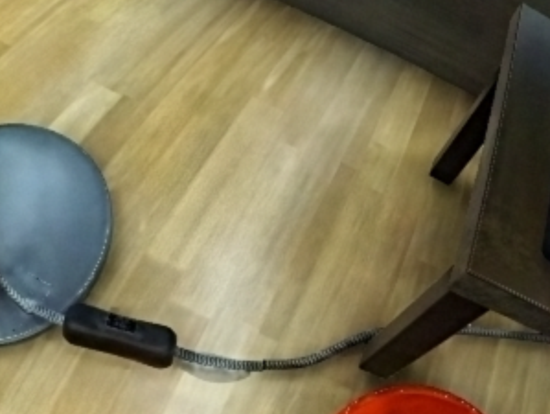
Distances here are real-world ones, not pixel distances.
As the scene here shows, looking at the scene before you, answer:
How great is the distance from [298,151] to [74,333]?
196 millimetres

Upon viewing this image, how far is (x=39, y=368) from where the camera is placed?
0.858ft

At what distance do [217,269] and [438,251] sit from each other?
150 millimetres

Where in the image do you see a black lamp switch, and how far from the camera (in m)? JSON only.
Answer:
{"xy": [78, 321], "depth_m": 0.257}

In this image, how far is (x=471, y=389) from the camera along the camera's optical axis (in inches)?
11.78

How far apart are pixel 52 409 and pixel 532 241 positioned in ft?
0.802

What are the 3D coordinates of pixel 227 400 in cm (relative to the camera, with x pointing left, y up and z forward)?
(2.8, -10.3, 27.3)

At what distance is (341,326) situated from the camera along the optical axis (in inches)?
12.12

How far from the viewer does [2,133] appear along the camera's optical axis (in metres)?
0.319

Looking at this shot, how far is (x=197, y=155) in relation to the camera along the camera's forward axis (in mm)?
353

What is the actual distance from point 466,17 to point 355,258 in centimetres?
22.0

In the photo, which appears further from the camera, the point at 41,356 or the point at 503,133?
the point at 41,356

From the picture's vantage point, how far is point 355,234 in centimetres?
34.4

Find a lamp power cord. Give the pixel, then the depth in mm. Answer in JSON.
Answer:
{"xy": [352, 341], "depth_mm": 297}

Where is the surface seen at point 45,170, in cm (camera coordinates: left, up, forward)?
(14.3, 2.2, 31.0)

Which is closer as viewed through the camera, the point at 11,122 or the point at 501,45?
the point at 11,122

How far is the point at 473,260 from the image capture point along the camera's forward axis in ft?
0.562

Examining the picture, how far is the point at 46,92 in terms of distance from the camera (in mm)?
357

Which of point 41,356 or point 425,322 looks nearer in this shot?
point 425,322
